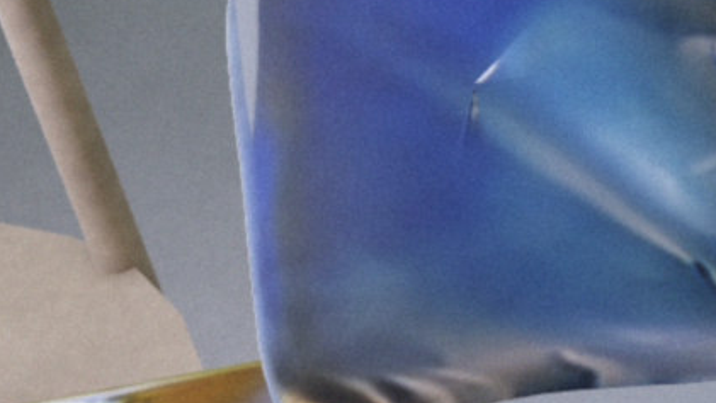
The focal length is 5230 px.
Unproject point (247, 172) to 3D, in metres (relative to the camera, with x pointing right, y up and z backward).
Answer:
(-0.053, 0.014, -2.504)

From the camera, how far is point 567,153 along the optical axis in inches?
95.86

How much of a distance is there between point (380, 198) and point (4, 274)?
0.71 metres

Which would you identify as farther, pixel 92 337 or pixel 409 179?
pixel 92 337

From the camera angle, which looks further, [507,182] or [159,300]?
[159,300]

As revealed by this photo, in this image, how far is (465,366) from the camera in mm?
2391

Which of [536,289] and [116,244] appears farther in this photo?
[116,244]

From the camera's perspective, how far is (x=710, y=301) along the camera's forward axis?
237.0cm

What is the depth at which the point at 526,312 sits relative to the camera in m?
2.39

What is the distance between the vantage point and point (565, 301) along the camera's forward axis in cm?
239.0

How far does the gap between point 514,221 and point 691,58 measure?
0.12 metres

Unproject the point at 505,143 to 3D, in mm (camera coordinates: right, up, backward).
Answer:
(69, 27, -2447)

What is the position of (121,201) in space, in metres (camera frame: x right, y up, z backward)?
(-0.139, 0.000, -3.079)

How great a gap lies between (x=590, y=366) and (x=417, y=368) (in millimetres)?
81

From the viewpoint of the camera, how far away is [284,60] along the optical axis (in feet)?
8.28

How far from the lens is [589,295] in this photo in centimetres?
238.9

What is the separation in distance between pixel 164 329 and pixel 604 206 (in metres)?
0.68

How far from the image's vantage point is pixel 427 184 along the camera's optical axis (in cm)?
245.0

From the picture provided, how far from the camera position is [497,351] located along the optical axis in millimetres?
2389

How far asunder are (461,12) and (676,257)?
0.593 feet

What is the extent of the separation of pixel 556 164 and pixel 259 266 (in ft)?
0.50
